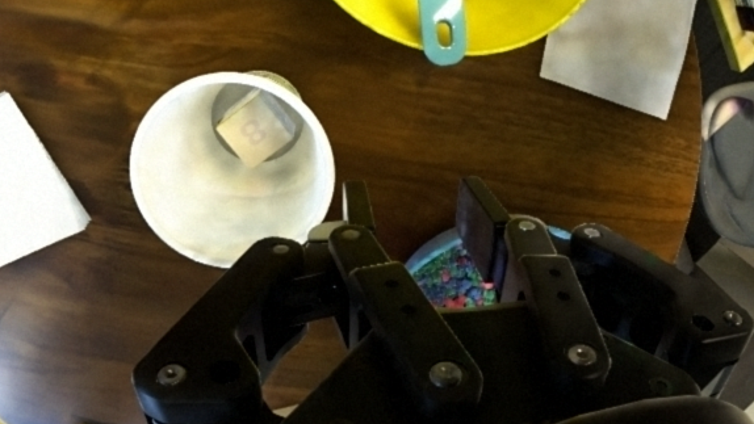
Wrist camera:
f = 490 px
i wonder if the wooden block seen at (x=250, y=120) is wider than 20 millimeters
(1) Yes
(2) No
1
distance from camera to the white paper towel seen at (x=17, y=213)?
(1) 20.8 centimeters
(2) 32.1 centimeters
2
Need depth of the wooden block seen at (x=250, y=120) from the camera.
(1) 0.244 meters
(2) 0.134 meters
1
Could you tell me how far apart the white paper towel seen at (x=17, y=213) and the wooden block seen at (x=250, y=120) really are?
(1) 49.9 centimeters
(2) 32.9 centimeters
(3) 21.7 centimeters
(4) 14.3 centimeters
3
